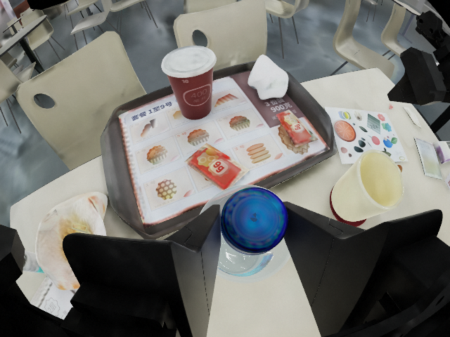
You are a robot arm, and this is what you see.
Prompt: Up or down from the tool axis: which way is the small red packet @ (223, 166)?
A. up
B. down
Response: B

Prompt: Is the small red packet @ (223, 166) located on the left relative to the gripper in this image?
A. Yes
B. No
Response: A

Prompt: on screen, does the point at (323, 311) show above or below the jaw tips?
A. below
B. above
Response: A

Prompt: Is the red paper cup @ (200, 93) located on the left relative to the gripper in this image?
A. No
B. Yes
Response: B

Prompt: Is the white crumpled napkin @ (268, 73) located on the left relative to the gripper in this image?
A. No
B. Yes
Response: A

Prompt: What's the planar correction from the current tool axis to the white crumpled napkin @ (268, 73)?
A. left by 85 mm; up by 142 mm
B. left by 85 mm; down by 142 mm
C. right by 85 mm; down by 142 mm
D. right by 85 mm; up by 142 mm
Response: D

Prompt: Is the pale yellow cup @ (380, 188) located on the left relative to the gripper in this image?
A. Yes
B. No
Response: B

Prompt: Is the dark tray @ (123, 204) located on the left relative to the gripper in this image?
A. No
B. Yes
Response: B

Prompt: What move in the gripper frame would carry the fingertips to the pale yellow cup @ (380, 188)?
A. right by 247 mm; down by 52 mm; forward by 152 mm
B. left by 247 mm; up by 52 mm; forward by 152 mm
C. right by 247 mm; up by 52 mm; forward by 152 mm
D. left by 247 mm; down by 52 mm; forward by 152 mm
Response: A

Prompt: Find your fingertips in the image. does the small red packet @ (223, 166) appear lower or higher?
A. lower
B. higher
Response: B

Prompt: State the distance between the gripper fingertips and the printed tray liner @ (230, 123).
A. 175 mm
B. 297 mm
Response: B

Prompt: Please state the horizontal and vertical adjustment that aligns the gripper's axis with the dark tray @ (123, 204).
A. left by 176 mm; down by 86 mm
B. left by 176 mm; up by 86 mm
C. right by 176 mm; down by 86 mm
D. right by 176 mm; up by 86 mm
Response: A

